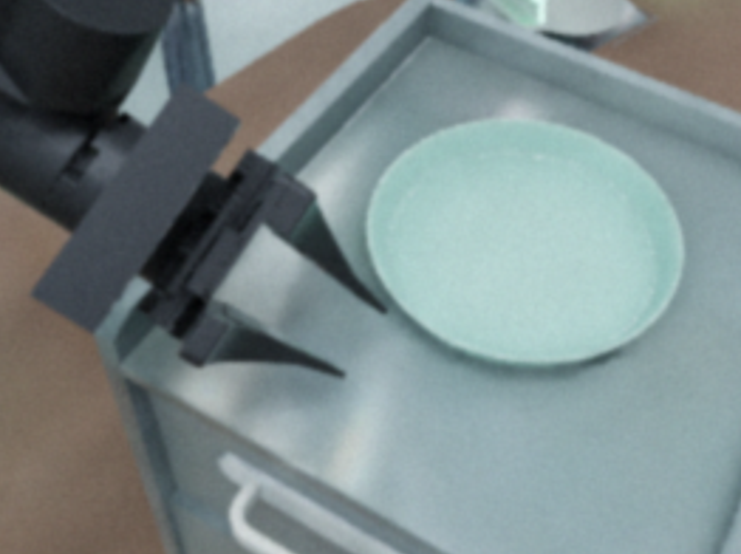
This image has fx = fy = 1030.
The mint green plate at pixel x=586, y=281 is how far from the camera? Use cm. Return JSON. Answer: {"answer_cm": 60.1}
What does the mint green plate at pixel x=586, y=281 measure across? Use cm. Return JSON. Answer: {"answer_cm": 18.4}
